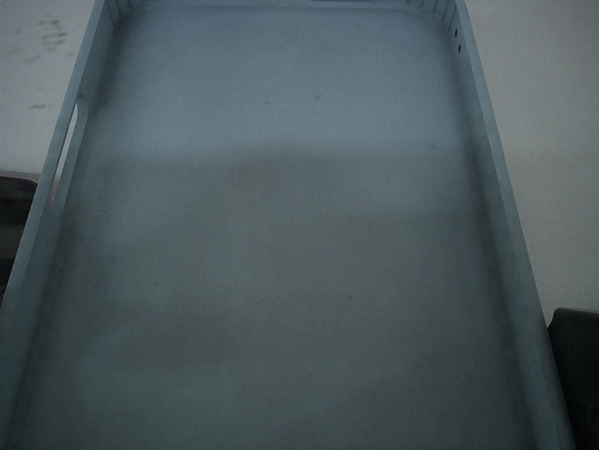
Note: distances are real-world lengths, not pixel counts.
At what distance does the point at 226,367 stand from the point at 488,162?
0.179ft

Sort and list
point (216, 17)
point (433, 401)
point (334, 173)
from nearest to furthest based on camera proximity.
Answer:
point (433, 401) → point (334, 173) → point (216, 17)

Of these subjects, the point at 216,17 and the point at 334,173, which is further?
the point at 216,17

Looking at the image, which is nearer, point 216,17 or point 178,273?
point 178,273

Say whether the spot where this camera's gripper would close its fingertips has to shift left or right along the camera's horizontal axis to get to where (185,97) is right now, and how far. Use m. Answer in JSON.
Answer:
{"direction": "left", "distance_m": 0.019}

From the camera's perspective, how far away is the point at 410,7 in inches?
4.91

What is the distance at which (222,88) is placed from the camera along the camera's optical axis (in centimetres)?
11.1

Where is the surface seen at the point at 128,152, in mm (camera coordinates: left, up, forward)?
(31, 13, 101)

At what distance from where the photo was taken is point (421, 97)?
0.362 ft

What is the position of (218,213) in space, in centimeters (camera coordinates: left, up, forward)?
(1.4, 0.2, 9.5)

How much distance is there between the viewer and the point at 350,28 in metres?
0.121

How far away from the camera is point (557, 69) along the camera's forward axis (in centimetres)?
18.0

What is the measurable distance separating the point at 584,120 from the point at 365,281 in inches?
4.54

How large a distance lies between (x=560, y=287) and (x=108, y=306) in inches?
4.16

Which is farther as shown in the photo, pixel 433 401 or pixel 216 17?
pixel 216 17

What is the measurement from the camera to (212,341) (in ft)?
0.273

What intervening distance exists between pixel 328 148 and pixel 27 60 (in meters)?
0.131

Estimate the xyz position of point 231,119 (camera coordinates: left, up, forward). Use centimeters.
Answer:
(1.3, 2.0, 10.6)

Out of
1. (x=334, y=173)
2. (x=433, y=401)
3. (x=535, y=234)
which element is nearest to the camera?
(x=433, y=401)

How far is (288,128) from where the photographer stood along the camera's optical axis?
0.105 metres

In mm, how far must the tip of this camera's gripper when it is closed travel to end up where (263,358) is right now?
3

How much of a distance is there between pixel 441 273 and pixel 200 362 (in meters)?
0.040

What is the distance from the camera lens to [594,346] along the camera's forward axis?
0.213 ft

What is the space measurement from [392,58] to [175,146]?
48 mm

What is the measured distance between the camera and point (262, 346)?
8.3 centimetres

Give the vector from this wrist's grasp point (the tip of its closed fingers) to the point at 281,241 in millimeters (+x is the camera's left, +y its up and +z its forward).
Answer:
(-1, 15, 13)
